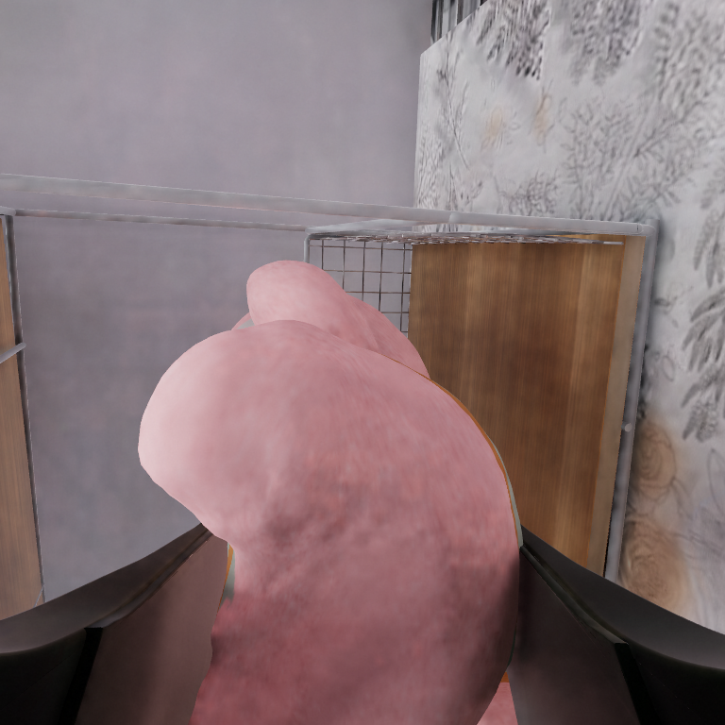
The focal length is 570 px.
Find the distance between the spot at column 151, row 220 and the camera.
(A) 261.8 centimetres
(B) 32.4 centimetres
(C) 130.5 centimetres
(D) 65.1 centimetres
(B)
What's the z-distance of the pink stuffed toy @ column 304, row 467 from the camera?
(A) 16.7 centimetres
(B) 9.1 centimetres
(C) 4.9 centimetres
(B)
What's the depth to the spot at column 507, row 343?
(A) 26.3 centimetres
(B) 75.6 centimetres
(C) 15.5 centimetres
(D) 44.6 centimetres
(A)
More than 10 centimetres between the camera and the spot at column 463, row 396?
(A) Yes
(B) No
(A)
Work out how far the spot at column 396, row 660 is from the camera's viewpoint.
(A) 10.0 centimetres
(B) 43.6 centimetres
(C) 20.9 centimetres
(A)
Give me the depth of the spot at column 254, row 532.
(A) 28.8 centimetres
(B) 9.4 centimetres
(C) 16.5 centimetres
(B)
